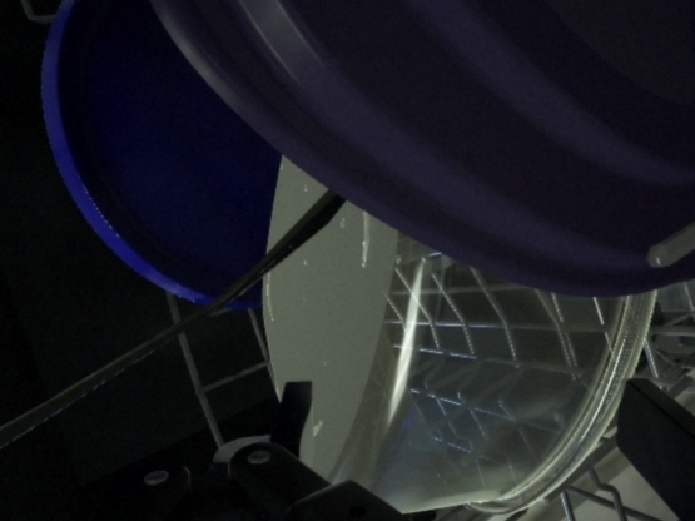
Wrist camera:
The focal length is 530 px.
<question>For this image, determine the depth of the spot at pixel (69,407). Report lengths in cm. Answer in a sentence.</question>
<answer>The camera sees the spot at pixel (69,407) at a depth of 84.9 centimetres.</answer>
<question>depth from camera for the spot at pixel (82,341)
Report lengths in cm. Answer in a sentence.</question>
<answer>The estimated depth of the spot at pixel (82,341) from the camera is 86.3 centimetres.</answer>
<question>What distance separates the spot at pixel (269,183) from the camera in cm? Answer in a sentence.</question>
<answer>Judging by eye, the spot at pixel (269,183) is 28.6 centimetres from the camera.</answer>
<question>What distance is the spot at pixel (87,301) from the camera at in cm? Answer in a sentence.</question>
<answer>The photo places the spot at pixel (87,301) at a depth of 87.1 centimetres.</answer>
<question>Say whether the spot at pixel (653,386) is located less than 20 centimetres from the camera that shot this.</question>
<answer>yes</answer>
<question>What is the depth value of the spot at pixel (654,469) in cm? Answer in a sentence.</question>
<answer>Measured from the camera, the spot at pixel (654,469) is 13.1 centimetres away.</answer>
<question>Please give distance of the spot at pixel (269,183) from the spot at pixel (87,301). Report lengths in cm. Answer in a sentence.</question>
<answer>The distance from the spot at pixel (269,183) to the spot at pixel (87,301) is 70.5 centimetres.</answer>
